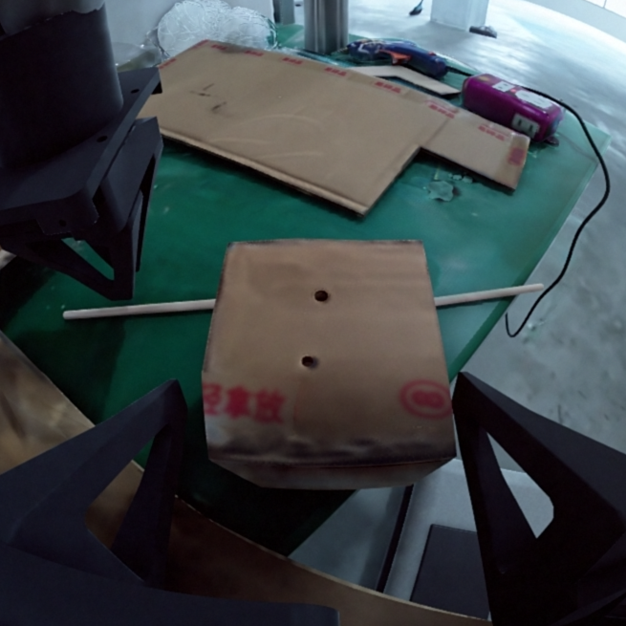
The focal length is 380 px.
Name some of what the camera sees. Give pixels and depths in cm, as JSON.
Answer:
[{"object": "flat brown cardboard sheet", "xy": [210, 93], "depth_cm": 33.2}, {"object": "long thin stick", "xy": [463, 297], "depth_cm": 20.0}, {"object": "purple power strip", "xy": [503, 97], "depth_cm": 30.0}, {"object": "small brown cardboard box", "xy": [280, 395], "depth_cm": 10.2}, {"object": "small brown cardboard offcut", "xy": [405, 75], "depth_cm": 38.1}]

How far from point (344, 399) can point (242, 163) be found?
0.23 metres

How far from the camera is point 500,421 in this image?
8.3 centimetres

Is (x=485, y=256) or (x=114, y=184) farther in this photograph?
(x=485, y=256)

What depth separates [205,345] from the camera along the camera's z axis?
194mm

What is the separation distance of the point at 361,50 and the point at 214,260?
14.92 inches

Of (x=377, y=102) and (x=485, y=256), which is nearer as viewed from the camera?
(x=485, y=256)

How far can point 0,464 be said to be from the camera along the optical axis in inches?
4.40

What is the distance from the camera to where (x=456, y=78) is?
0.40 m

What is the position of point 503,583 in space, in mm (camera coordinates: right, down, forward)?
(48, 71, 72)

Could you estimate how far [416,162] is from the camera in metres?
0.28

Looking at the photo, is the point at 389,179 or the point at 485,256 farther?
the point at 389,179

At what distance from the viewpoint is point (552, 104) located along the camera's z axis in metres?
0.29

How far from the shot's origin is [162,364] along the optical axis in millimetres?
189

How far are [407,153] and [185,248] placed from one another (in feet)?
0.59

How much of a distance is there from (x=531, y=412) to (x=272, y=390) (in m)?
0.07

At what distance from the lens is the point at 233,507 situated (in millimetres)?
148

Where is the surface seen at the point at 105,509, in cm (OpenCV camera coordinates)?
(-7.6, 7.1, 11.2)
